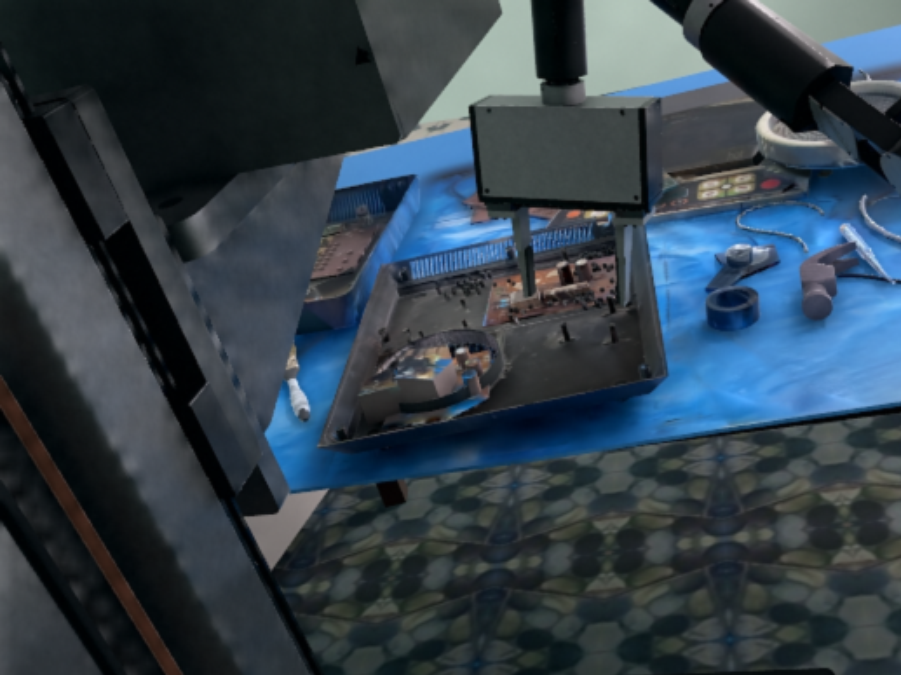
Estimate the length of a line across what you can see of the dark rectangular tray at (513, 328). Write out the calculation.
True size ≈ 30.9 cm
Edges: (347, 363), (656, 300)
Size in the image = √((656 − 347)² + (363 − 300)²) = 315 px
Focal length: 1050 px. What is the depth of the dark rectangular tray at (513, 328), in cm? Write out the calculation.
Depth = focal length × true size / size in the image = 1050 × 30.9 / 315 = 103.0 cm
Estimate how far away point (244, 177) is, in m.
0.412
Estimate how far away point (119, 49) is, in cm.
38.8
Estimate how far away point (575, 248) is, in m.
1.158
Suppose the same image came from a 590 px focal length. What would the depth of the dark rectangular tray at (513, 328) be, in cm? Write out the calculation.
Depth = focal length × true size / size in the image = 590 × 30.9 / 315 = 57.9 cm
